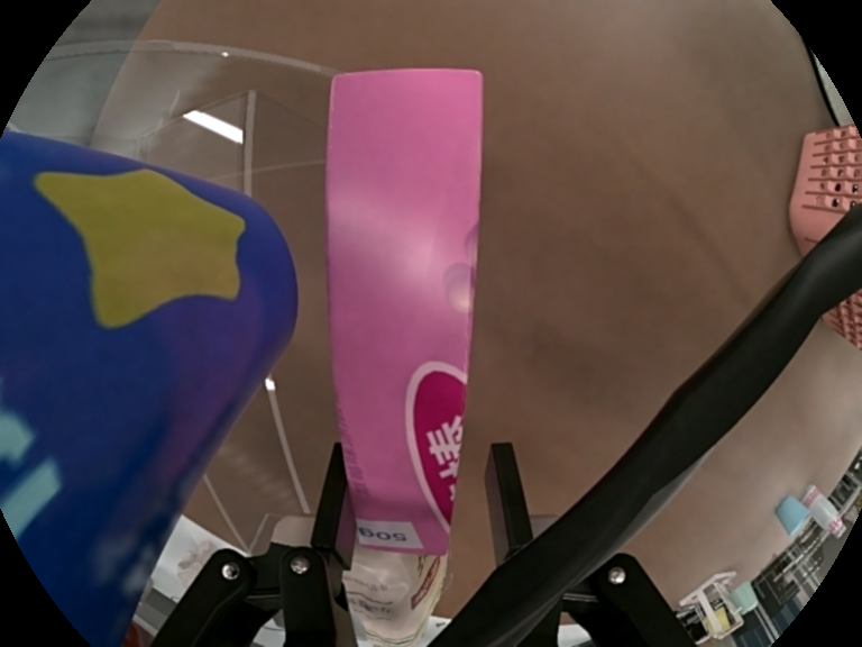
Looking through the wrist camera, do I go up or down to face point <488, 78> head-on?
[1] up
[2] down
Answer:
[1] up
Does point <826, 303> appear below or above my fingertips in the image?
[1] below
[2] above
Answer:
[2] above
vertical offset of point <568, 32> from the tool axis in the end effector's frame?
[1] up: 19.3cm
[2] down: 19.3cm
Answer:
[1] up: 19.3cm
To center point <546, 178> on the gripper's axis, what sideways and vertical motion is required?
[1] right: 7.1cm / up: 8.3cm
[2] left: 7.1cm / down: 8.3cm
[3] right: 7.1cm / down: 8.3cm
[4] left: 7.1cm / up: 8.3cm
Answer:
[1] right: 7.1cm / up: 8.3cm
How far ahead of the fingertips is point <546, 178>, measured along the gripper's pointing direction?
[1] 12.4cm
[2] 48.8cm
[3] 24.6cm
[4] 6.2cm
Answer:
[1] 12.4cm
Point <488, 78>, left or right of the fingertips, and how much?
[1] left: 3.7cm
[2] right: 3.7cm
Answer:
[2] right: 3.7cm
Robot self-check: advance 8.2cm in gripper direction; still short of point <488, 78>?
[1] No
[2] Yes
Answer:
[2] Yes
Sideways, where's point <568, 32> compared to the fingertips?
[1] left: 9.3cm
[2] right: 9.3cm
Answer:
[2] right: 9.3cm
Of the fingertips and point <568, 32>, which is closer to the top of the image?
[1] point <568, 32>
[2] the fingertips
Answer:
[1] point <568, 32>
